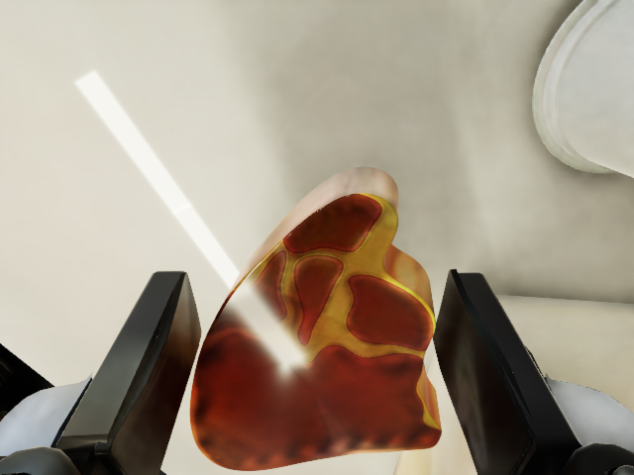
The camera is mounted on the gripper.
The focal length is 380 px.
I'd like to know which is nearer the camera: the spot at 588,271 or the spot at 575,158. Answer in a sentence.
Comparing how far the spot at 588,271 and the spot at 575,158 are from the camera, the nearer is the spot at 575,158.
Any idea how far the spot at 588,271 is from the spot at 458,179? Measure in centimetres. Round it. Answer in a sentence.
The 3D distance between the spot at 588,271 and the spot at 458,179 comes to 6 cm.
Could you figure out which of the spot at 458,179 and the spot at 353,364 is farther away? Answer in a sentence.
Given the spot at 458,179 and the spot at 353,364, the farther one from the lens is the spot at 458,179.
From where this photo was taken, how far away is the spot at 232,73? Measure in centimetres. Round it. Answer in a sentence.
The image puts the spot at 232,73 at a depth of 10 cm.
